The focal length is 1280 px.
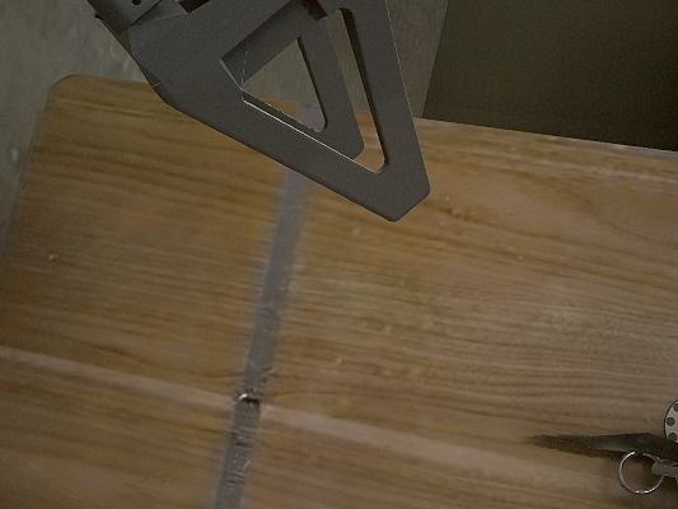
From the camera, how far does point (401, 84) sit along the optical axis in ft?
1.140

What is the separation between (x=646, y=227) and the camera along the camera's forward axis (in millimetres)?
820

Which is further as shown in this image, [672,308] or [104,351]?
[104,351]

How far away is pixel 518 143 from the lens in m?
0.859

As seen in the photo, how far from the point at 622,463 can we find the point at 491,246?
0.170m

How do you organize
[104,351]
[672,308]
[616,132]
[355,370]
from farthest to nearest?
1. [616,132]
2. [104,351]
3. [355,370]
4. [672,308]

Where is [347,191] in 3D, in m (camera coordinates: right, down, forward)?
(0.002, -0.017, 0.353)

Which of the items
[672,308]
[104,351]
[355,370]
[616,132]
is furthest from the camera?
[616,132]

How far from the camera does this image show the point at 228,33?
0.321m

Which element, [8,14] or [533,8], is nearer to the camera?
[8,14]

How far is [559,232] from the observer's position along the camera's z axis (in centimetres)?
83.7

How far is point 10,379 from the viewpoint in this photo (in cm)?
93.4

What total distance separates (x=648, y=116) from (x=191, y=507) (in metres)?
1.067

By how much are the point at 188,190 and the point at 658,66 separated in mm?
1003

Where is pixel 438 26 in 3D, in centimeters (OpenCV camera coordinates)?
(14.2, -32.7, 183.5)

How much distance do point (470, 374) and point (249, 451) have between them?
159 mm

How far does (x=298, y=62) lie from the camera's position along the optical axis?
1.404 meters

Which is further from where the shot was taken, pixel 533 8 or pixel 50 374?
pixel 533 8

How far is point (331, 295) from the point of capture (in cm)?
87.4

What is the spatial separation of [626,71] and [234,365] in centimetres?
104.1

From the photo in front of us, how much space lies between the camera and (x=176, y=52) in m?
0.321

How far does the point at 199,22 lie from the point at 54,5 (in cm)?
68.8

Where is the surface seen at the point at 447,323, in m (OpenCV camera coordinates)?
(0.071, 0.046, 0.845)
